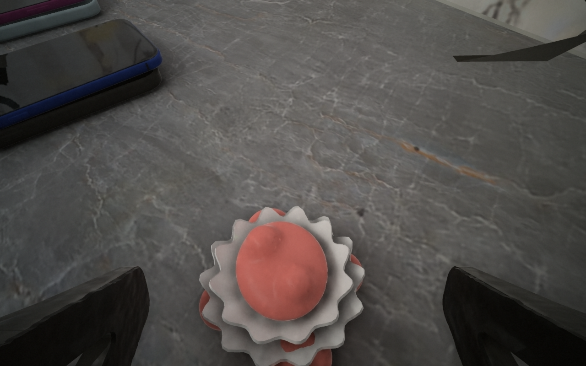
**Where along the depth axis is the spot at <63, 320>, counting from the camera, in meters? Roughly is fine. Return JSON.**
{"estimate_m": 0.06}

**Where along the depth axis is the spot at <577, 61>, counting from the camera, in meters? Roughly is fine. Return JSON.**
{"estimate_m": 0.23}

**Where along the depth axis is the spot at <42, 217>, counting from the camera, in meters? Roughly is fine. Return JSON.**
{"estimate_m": 0.15}

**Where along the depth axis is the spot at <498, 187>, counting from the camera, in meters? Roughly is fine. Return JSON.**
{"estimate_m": 0.16}

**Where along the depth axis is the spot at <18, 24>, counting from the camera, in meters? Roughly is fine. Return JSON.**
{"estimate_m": 0.25}

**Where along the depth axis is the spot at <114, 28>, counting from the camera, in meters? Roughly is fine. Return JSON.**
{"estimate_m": 0.23}

